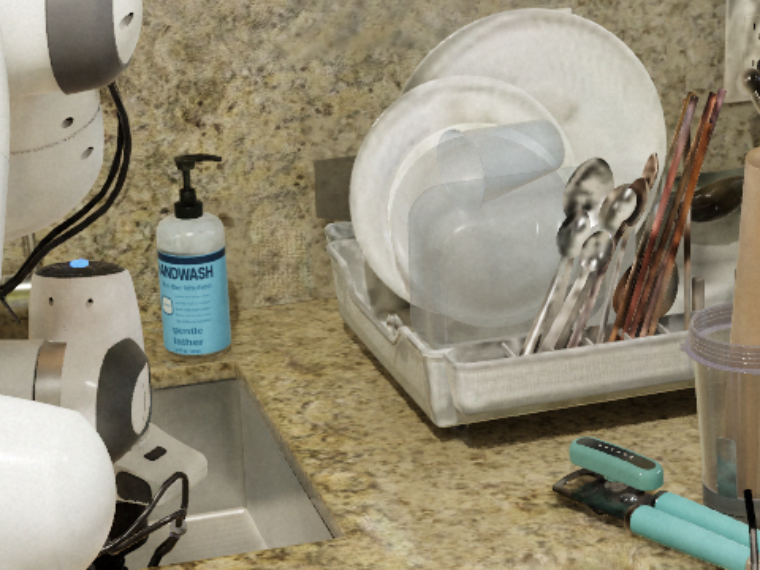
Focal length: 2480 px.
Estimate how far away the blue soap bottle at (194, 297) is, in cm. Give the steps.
Physical size ≈ 13.0 cm
Edge pixels: (189, 220), (198, 357)
Apparent size = √((198 − 189)² + (357 − 220)²) = 137 px
Distance = focal length × physical size ÷ apparent size = 2480 × 13.0 ÷ 137 = 235.3 cm
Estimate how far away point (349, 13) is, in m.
2.335
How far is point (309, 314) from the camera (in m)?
2.387
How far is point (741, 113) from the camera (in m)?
2.481
